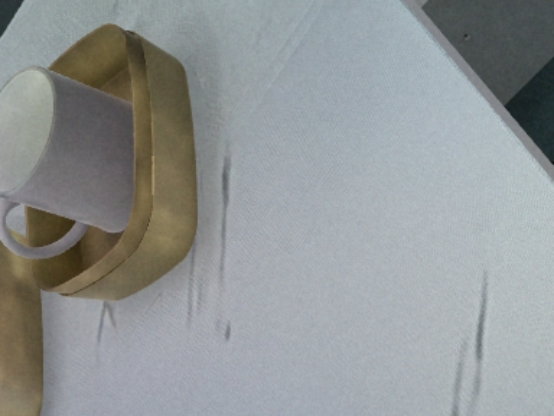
Depth comparison of the surface at (518, 31) and the white mug @ (65, 126): the farther is the surface at (518, 31).
As the crow flies, the white mug @ (65, 126) to the gold container @ (173, 162) is 75 mm.
The vector from the surface at (518, 31) to the surface at (44, 226) has a length of 816 mm.
By my estimate, the surface at (178, 236) is 1173 mm from the camera.
The surface at (139, 156) lies at roughly 1162 mm from the camera.
From the viewpoint of this photo, the gold container @ (173, 162) is 1184 mm away.
